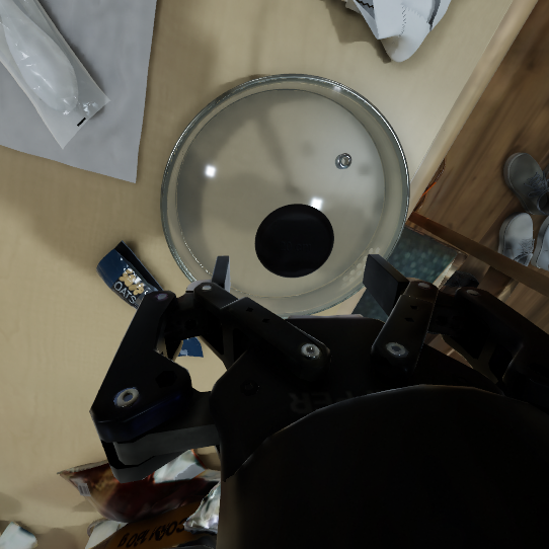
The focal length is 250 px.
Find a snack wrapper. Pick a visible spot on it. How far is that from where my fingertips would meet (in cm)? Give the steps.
Where the fingertips would meet: at (295, 260), depth ≈ 17.4 cm
Snack wrapper: at (134, 286), depth ≈ 25.5 cm
Ahead = object depth - fingertip depth = 25.5 - 17.4 = 8.1 cm
Right of the fingertips ≈ -14.9 cm
Down from the fingertips ≈ 2.7 cm
Total distance = √(ahead² + right² + down²) = √(8.1² + (-14.9)² + 2.7²) = 17.2 cm
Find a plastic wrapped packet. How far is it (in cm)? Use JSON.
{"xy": [14, 11], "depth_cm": 15.7}
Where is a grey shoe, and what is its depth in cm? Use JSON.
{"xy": [520, 181], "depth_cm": 97.4}
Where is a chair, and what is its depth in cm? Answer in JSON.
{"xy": [426, 255], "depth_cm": 61.5}
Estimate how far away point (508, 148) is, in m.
0.960
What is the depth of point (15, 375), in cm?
32.6
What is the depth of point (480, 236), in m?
1.121
